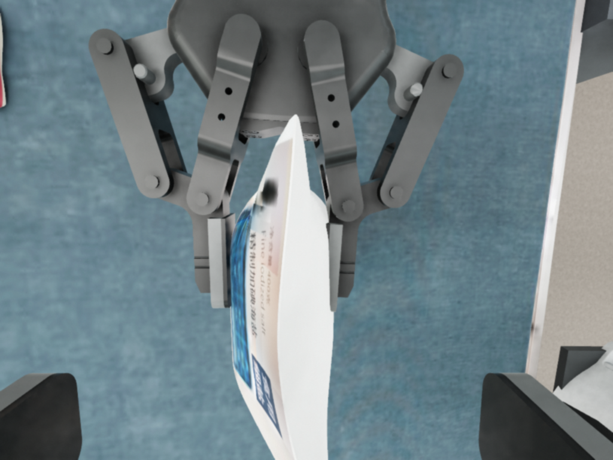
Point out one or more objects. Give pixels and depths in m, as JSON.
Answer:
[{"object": "white pouch", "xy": [299, 372], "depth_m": 0.089}]

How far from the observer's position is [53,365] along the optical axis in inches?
12.82

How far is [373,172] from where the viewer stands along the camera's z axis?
14.2cm

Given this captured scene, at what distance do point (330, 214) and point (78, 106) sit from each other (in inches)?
11.60

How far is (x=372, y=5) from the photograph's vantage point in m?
0.112

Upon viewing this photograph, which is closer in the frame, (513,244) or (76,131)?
(76,131)

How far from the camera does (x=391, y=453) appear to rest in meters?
0.367

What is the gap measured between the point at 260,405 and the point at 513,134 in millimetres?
349

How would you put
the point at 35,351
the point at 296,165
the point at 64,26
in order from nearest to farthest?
the point at 296,165
the point at 64,26
the point at 35,351

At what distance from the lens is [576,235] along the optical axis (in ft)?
3.738

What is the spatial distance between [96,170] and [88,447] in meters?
0.296

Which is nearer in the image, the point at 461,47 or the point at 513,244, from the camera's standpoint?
the point at 461,47

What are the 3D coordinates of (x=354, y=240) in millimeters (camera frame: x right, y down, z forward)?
(19, 4, 129)

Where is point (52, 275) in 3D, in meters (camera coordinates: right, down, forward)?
(-0.250, 0.045, 0.312)

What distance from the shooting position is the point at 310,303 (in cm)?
10.2

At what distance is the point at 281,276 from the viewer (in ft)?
0.238

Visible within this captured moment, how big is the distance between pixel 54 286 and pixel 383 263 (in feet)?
1.091

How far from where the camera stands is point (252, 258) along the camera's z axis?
98 mm
